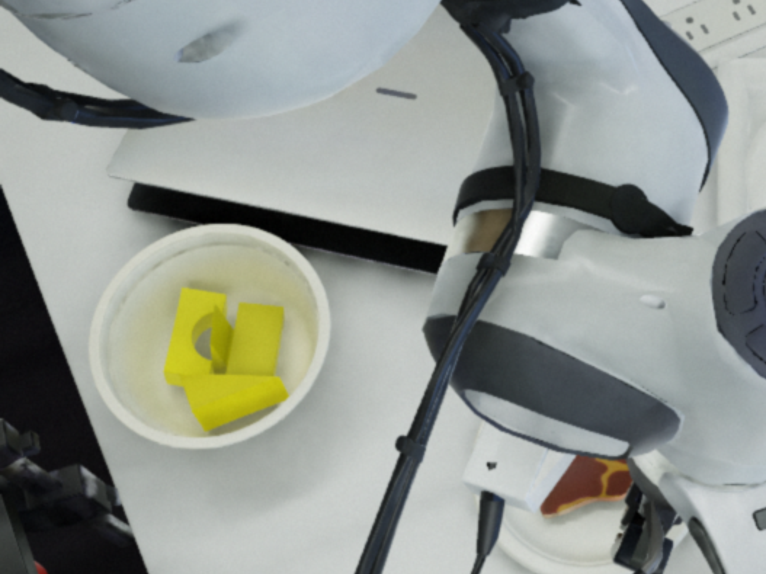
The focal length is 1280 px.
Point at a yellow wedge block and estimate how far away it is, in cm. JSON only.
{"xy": [265, 391], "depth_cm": 83.1}
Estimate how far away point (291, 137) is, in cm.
87.1
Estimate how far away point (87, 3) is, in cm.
28.8
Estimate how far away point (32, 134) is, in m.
0.939
